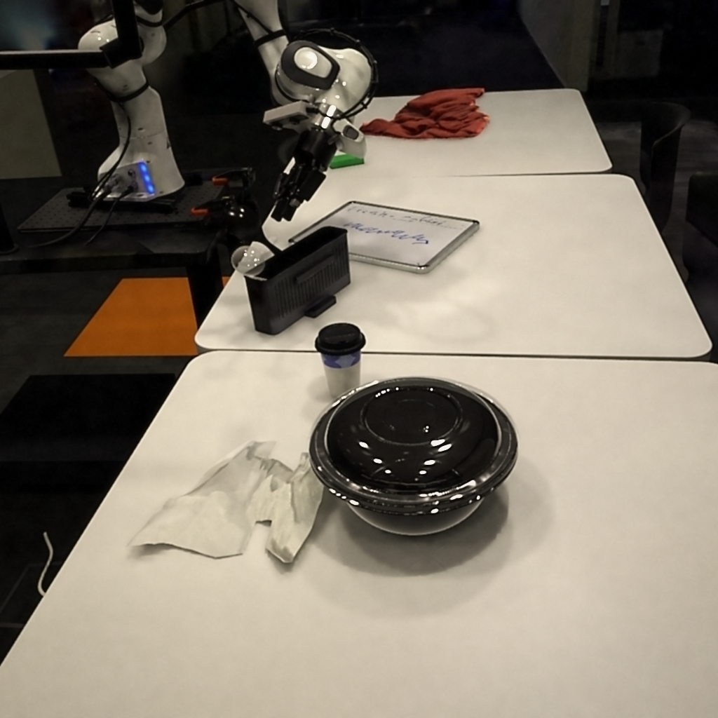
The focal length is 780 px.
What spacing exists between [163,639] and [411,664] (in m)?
0.28

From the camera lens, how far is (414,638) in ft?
2.80

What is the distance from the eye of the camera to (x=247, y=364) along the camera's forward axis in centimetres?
135.5

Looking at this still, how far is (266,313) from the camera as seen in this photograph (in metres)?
1.41

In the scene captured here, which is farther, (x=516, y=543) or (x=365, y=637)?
(x=516, y=543)

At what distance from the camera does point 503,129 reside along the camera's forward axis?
8.045 feet

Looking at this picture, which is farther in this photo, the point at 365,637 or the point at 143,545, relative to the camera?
the point at 143,545

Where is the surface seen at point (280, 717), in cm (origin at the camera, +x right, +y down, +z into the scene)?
(-7.9, 36.0, 78.3)

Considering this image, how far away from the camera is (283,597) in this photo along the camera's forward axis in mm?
914

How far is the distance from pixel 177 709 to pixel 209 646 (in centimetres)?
7.8

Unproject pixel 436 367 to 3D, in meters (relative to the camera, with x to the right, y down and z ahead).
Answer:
(0.130, 0.014, 1.307)

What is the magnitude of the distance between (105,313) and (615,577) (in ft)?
8.69

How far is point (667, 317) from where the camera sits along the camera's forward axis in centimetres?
140.0

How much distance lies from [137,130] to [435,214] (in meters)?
0.72

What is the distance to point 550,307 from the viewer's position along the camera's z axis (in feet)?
4.79

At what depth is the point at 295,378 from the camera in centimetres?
130.7

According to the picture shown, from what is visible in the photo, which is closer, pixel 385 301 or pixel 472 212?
pixel 385 301
